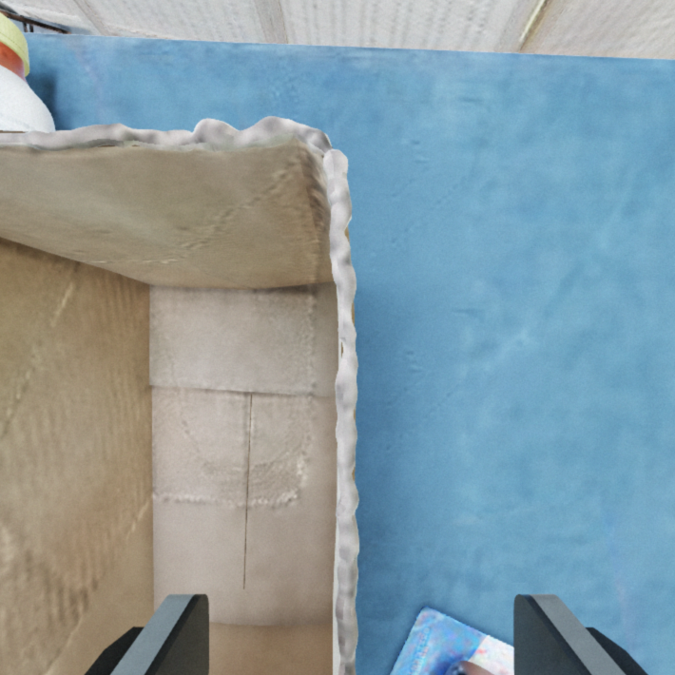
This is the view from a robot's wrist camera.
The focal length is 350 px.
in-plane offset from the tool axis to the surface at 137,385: 5.0 in left and 1.4 in up
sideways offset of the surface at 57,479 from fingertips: 5.2 in left
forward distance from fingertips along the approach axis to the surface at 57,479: 3.4 in
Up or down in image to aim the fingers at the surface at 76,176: Up
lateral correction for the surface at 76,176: Left
